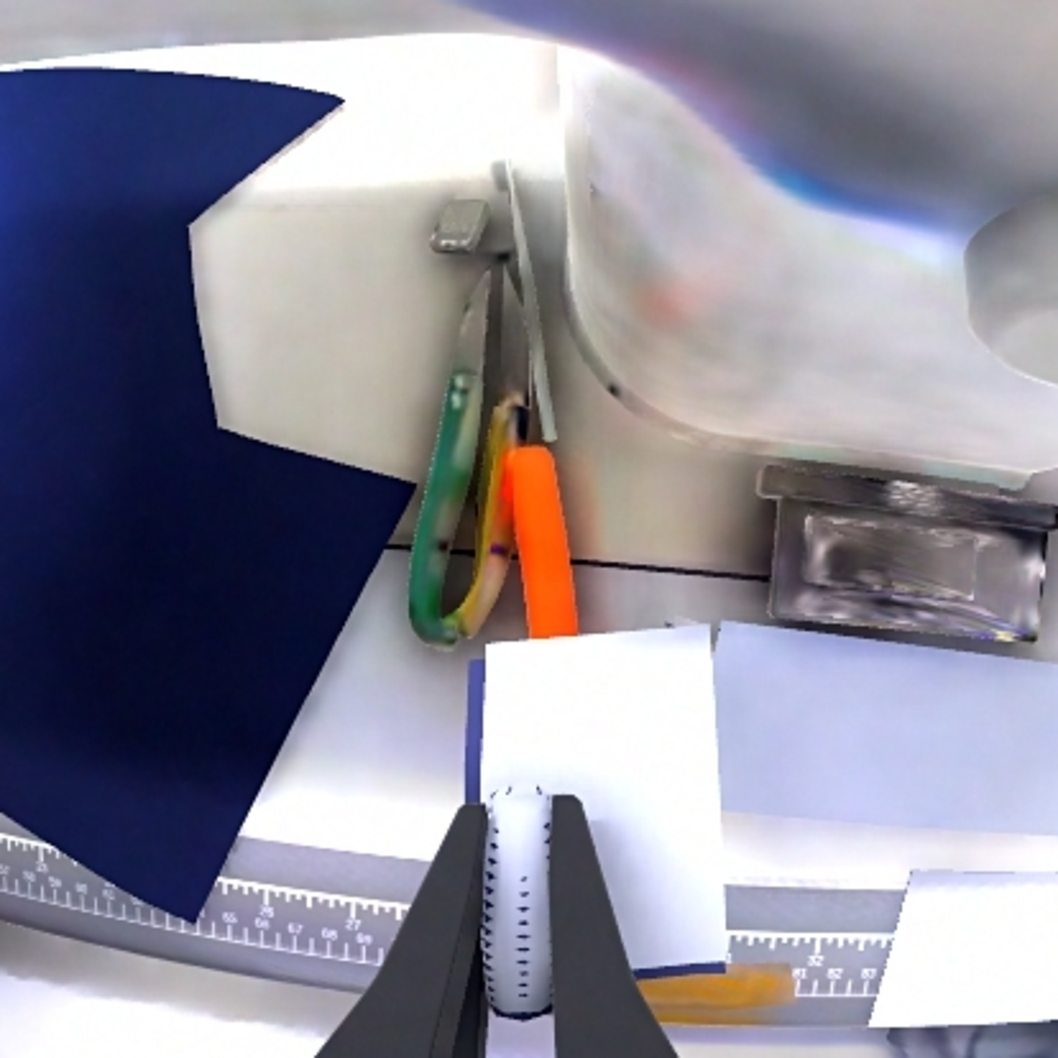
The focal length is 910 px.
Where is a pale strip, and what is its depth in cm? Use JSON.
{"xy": [913, 765], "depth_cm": 22.9}
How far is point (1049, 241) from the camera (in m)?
0.083
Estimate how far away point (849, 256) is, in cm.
10.9
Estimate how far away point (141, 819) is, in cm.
23.3
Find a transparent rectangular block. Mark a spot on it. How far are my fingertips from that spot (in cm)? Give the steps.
Where the fingertips would meet: pixel (521, 824), depth ≈ 11.9 cm
Transparent rectangular block: pixel (862, 545), depth ≈ 21.9 cm
Ahead = object depth - fingertip depth = 21.9 - 11.9 = 10.0 cm
Right of the fingertips ≈ 7.8 cm
Down from the fingertips ≈ -4.5 cm
Total distance = √(ahead² + right² + down²) = √(10.0² + 7.8² + (-4.5)²) = 13.5 cm
